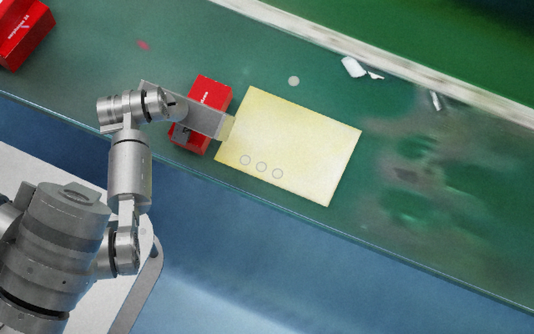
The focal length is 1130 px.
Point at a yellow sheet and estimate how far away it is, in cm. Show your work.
Position in the image: (309, 159)
Edges: (271, 183), (303, 107)
Apparent size = √((303 - 271)² + (183 - 107)²) = 82 px
Actual size ≈ 15.0 cm
Distance from the camera = focal length · actual size / apparent size = 1130 · 15.0 / 82 = 206.7 cm
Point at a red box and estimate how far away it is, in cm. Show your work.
Position in the image: (15, 45)
Edges: (4, 67), (48, 7)
Apparent size = √((48 - 4)² + (67 - 7)²) = 74 px
Actual size ≈ 13.4 cm
Distance from the camera = focal length · actual size / apparent size = 1130 · 13.4 / 74 = 204.6 cm
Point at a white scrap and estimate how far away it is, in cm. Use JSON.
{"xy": [352, 65], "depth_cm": 200.9}
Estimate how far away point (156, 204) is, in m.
2.569
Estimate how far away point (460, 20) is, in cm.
204.4
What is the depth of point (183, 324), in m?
2.476
